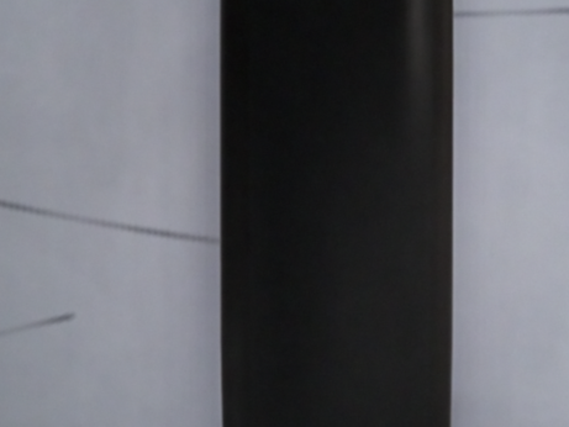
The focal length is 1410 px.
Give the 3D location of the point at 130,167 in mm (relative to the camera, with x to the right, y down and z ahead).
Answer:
(-23, -7, 209)

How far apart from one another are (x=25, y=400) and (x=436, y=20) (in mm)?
85

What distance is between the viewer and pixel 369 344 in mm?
171

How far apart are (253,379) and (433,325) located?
0.075ft

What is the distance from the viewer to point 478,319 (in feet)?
0.68

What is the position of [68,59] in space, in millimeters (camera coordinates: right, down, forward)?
(-32, -23, 209)

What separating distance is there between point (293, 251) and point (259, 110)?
0.02 m

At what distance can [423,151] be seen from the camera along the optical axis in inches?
6.72

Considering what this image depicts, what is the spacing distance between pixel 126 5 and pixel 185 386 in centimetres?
5.7

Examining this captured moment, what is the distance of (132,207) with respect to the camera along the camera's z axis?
0.21m

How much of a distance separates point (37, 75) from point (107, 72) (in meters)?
0.01

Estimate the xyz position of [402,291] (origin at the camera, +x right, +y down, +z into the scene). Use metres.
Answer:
(0.014, 0.009, 0.171)

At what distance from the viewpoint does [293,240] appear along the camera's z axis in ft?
0.56

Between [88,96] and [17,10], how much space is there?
1.6 centimetres

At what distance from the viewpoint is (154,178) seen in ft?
0.68

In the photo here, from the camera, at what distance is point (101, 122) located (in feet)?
0.68

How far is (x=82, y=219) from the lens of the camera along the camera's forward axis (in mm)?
209

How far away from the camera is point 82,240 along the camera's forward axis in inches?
8.22
